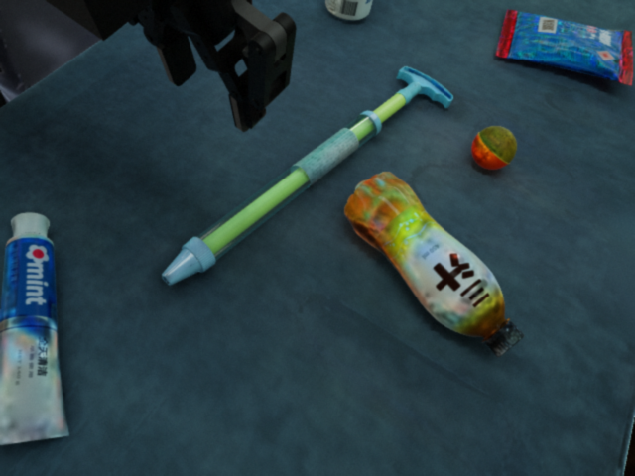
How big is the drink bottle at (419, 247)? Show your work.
Real size ≈ 18.0 cm
Opposite edges: (360, 182), (497, 332)
Size in pixels = √((497 - 360)² + (332 - 182)²) = 203 px
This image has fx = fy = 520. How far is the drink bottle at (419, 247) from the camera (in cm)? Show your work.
Depth = focal length × real size / size in pixels = 520 × 18.0 / 203 = 46.1 cm
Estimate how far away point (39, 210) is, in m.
0.490
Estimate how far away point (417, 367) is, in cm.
45.8
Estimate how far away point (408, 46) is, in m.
0.711
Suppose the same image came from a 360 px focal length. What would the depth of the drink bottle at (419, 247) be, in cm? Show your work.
Depth = focal length × real size / size in pixels = 360 × 18.0 / 203 = 31.9 cm
